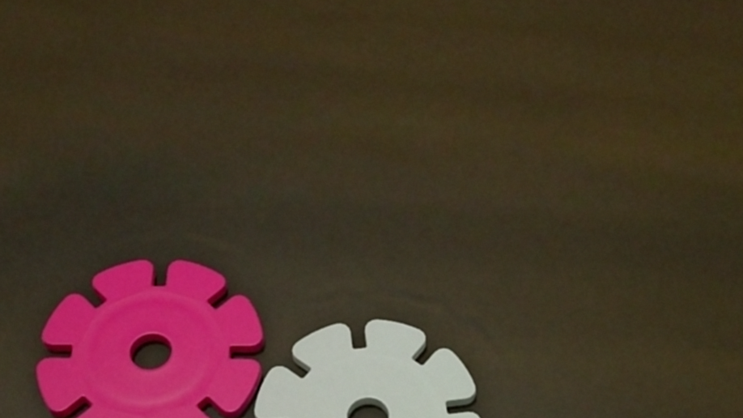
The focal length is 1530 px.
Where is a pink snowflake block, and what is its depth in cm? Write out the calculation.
Position in the image: (232, 381)
Edges: (45, 358), (230, 358)
Size in pixels = 230 - 45 = 185 px
Actual size ≈ 2.6 cm
Depth = focal length · actual size / size in pixels = 1530 · 2.6 / 185 = 21.5 cm
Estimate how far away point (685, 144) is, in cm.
25.1
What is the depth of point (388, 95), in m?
0.253
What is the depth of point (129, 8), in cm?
26.0
